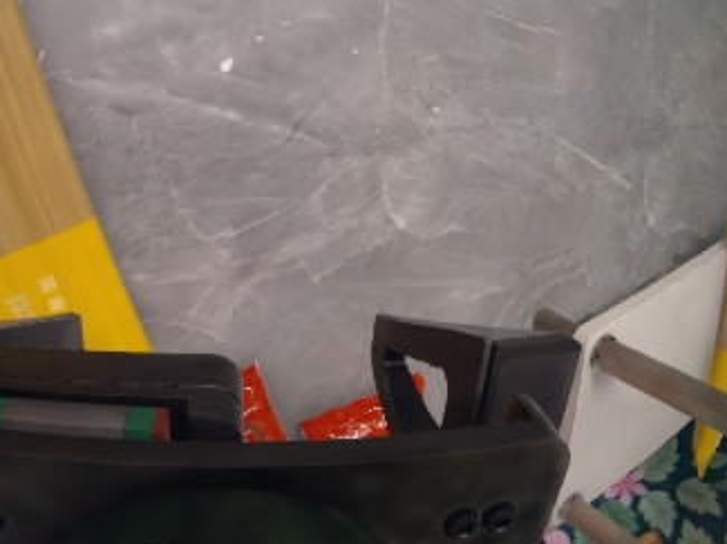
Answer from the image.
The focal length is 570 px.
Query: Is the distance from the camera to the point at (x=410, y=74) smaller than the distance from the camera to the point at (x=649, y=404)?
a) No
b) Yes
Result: b)
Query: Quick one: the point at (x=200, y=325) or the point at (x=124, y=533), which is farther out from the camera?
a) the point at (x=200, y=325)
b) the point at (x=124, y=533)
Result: a)
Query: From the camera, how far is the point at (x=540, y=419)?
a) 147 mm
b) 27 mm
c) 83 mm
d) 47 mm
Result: c)
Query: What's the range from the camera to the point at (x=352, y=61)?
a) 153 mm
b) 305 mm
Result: b)
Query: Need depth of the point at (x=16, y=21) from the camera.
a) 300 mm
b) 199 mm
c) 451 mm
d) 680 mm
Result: b)
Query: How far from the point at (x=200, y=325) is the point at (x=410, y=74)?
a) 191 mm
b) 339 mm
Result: a)
